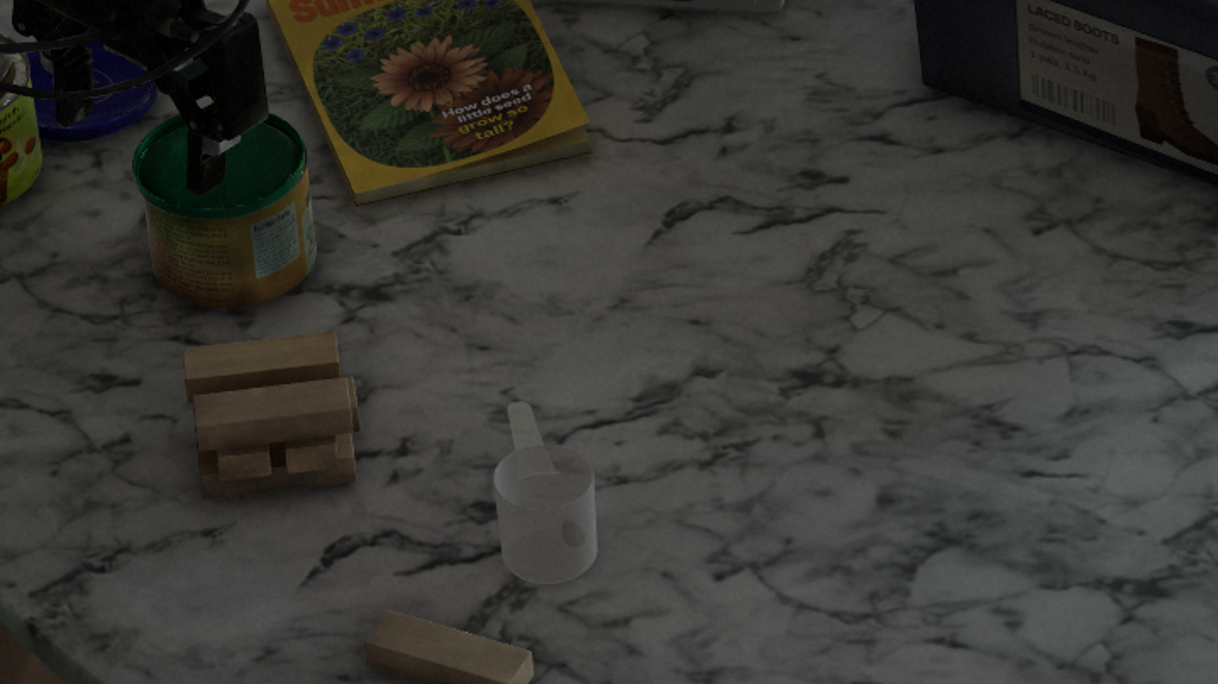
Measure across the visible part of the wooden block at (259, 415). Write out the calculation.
Actual size: about 7.5 cm
Opposite edges: (195, 423), (350, 405)
Size in the image = sqrt((350 - 195)^2 + (423 - 405)^2) = 156 px
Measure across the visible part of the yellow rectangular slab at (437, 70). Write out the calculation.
Actual size: about 13.1 cm
Opposite edges: (313, 113), (546, 34)
Size in the image = sqrt((546 - 313)^2 + (113 - 34)^2) = 246 px
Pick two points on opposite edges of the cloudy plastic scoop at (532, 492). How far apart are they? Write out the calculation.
Actual size: about 4.6 cm
Opposite edges: (494, 494), (594, 489)
Size in the image = sqrt((594 - 494)^2 + (494 - 489)^2) = 100 px
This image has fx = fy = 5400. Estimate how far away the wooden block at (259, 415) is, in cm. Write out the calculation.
Depth = focal length * actual size / size in the image = 5400 * 7.5 / 156 = 259.6 cm
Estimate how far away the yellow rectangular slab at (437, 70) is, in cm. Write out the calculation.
Depth = focal length * actual size / size in the image = 5400 * 13.1 / 246 = 287.6 cm
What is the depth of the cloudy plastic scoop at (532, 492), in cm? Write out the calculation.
Depth = focal length * actual size / size in the image = 5400 * 4.6 / 100 = 248.4 cm
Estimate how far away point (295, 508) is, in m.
2.592
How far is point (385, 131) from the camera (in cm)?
281.7
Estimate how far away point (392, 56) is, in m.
2.867
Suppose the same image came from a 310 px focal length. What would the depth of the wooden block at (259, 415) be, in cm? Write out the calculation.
Depth = focal length * actual size / size in the image = 310 * 7.5 / 156 = 14.9 cm
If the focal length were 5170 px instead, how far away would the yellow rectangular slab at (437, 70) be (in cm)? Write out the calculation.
Depth = focal length * actual size / size in the image = 5170 * 13.1 / 246 = 275.3 cm
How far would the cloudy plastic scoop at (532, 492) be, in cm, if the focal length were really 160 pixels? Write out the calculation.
Depth = focal length * actual size / size in the image = 160 * 4.6 / 100 = 7.4 cm
